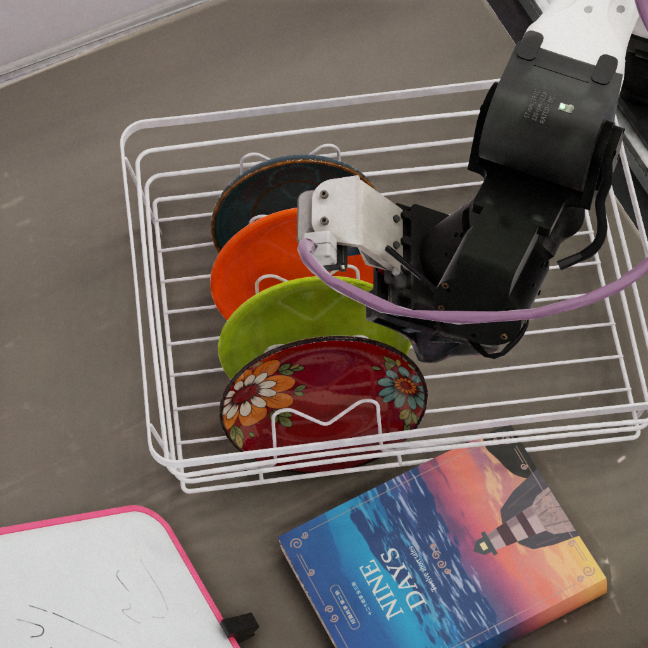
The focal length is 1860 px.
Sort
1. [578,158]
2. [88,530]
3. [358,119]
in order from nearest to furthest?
[578,158] < [88,530] < [358,119]

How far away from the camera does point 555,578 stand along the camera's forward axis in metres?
1.411

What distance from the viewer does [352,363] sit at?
1402 mm

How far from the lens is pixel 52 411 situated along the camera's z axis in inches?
59.50

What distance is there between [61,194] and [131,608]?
41.8cm

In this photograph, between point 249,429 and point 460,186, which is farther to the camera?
point 460,186

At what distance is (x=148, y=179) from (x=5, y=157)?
0.154 meters

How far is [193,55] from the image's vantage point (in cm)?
167.9

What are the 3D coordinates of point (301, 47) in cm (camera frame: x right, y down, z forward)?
(-2.0, -25.0, 168.2)

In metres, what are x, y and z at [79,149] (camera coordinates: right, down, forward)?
(-0.215, -0.153, 1.632)

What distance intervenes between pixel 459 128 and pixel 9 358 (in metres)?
0.441

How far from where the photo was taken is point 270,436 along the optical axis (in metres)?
1.452

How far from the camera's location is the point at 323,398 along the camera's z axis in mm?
1427

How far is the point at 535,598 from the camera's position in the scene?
55.26 inches

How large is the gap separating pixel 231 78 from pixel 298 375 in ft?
1.223

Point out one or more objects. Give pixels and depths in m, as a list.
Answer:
- white wire dish rack [171,464]: 1.363 m
- black stand [240,633]: 1.390 m

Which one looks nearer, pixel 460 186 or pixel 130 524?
pixel 130 524

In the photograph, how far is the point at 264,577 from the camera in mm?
1442
